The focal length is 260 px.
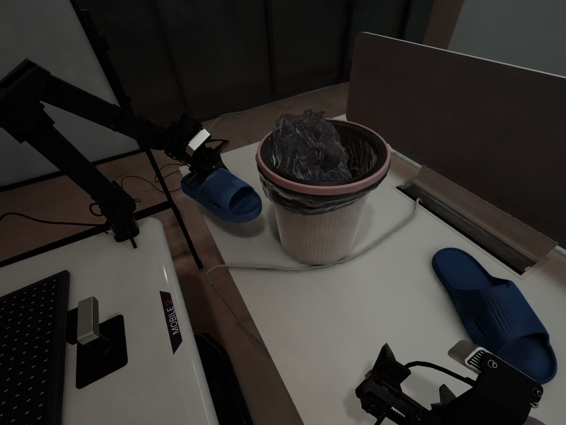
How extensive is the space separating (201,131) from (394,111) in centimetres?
63.1

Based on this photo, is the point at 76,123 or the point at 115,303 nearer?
the point at 115,303

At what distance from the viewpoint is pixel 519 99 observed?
1.853 ft

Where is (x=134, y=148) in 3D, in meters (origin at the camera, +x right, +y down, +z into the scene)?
(-0.663, -0.285, 1.168)

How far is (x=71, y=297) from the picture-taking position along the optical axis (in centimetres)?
59.1

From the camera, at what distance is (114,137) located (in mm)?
1105

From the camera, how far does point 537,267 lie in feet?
1.924

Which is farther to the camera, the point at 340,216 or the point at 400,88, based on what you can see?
the point at 400,88

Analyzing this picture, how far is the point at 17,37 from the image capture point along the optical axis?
2.667ft

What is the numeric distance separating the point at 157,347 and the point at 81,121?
0.963 m

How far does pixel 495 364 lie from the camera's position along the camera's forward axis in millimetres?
229

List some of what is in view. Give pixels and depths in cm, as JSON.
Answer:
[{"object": "blue slipper", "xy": [510, 328], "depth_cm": 43.5}, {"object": "gray cable", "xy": [239, 265], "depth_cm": 61.5}, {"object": "clear plastic trash", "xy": [325, 156], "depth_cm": 41.8}]

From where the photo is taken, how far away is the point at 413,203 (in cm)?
75.2

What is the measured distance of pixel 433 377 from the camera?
447 mm

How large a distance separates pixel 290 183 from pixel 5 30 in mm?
1054

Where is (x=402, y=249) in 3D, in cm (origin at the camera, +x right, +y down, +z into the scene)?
(29.5, 9.0, 64.1)

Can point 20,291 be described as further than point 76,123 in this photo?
No

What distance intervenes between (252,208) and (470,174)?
60.8 cm
